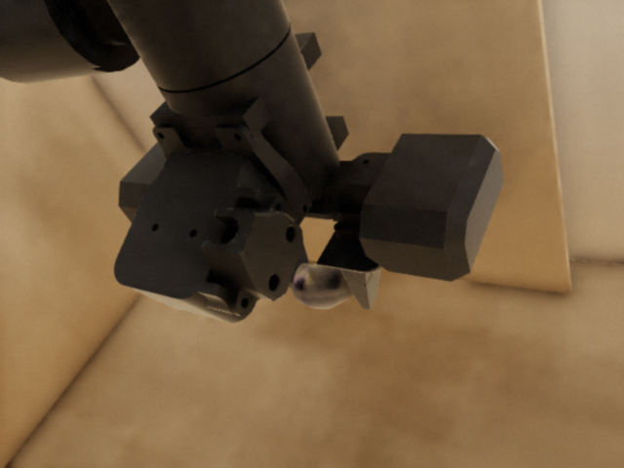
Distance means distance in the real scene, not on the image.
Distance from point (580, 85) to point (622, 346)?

13.4 cm.

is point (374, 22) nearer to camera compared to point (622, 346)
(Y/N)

Y.

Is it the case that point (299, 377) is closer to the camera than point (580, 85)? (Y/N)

N.

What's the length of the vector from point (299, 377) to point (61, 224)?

21.3 cm.

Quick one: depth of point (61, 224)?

39.7 cm.

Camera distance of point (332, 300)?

28.6 cm.

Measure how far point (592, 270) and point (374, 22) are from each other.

19.4 cm.

